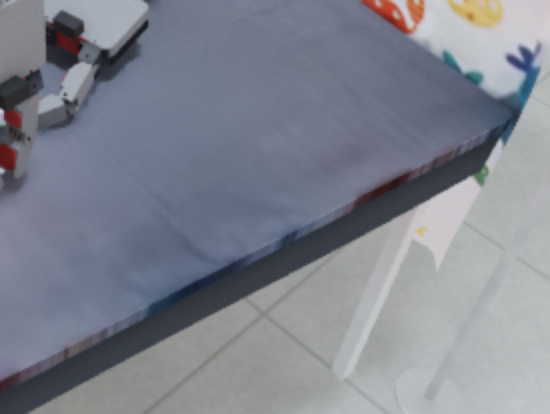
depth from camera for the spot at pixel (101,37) 1357 millimeters
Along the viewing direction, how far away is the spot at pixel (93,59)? 1335 millimeters
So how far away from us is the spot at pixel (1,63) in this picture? 1056 millimeters
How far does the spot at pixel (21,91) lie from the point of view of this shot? 1075 millimeters
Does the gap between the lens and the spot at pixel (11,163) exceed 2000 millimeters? no
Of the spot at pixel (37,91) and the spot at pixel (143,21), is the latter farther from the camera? yes
